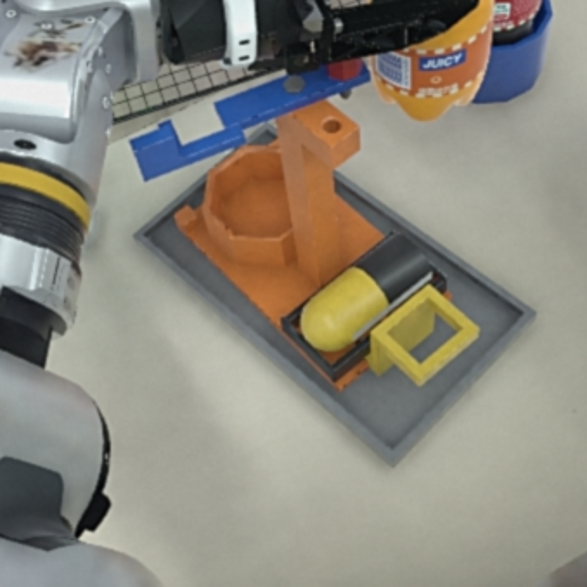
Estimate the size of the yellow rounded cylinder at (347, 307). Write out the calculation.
Actual span ≈ 5.0 cm
Opposite edges: (308, 340), (376, 284)
Apparent span = √((376 − 308)² + (340 − 284)²) = 88 px
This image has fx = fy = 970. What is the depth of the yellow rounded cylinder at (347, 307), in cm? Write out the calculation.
Depth = focal length × actual span ÷ apparent span = 970 × 5.0 ÷ 88 = 55.1 cm
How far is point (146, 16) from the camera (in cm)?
40.0
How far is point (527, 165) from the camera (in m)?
0.634
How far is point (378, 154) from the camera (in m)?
0.657
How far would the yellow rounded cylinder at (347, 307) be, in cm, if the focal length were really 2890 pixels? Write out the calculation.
Depth = focal length × actual span ÷ apparent span = 2890 × 5.0 ÷ 88 = 164.2 cm
